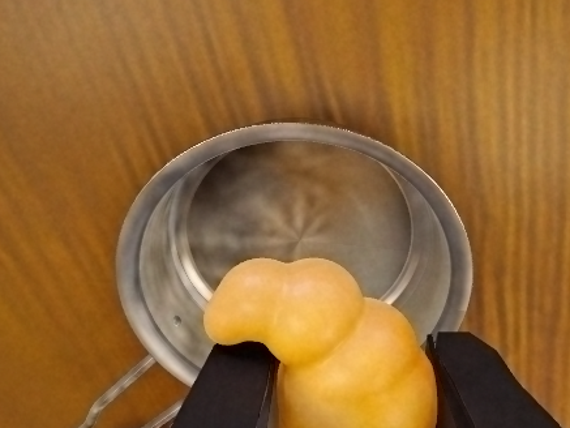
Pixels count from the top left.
(1) Tell me if point 222,105 is beyond 6 cm from the camera. Yes or no?
Solution: yes
(2) checking depth order, point 438,243 or the croissant at pixel 371,352 nearer the camera? Tell me briefly.
Solution: Should be the croissant at pixel 371,352.
(3) which one is more distant point 418,168 or point 274,292
Tell me briefly.
Solution: Probably point 418,168.
